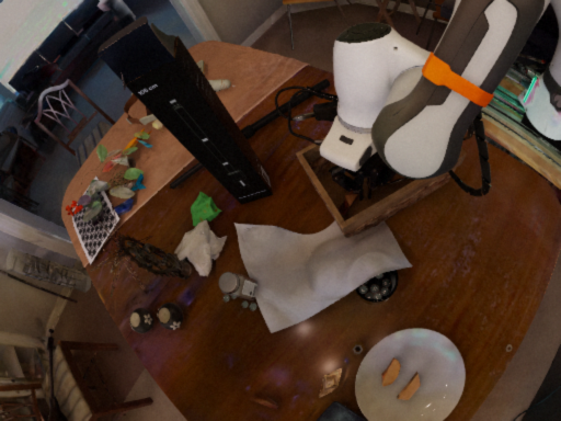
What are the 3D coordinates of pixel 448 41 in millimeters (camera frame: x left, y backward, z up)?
(-132, -173, 133)

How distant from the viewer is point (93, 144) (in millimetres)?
1646

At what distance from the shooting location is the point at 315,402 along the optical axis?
49.8 centimetres

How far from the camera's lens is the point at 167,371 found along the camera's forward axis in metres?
0.61

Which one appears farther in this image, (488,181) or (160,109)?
(160,109)

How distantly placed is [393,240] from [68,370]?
5.400ft

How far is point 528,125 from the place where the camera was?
1.637 ft

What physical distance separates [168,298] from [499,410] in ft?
4.99

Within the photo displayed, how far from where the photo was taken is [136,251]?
560 millimetres

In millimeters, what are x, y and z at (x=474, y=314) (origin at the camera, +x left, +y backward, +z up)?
(-395, -469, -210)

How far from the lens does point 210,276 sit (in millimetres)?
677

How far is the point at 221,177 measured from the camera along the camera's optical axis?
60.2 centimetres

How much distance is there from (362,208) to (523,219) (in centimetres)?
39.5

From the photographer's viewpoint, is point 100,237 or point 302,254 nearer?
point 302,254

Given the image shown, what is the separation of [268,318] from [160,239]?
39.0 centimetres

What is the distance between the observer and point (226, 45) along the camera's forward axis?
1048 mm

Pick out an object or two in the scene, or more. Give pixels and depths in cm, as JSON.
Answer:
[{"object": "white crumpled tissue", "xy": [193, 240], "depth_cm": 68.5}, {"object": "tall black cardboard box", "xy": [176, 102], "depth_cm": 39.8}, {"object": "white sheet", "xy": [284, 266], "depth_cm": 63.2}]

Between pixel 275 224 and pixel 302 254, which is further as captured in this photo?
pixel 275 224
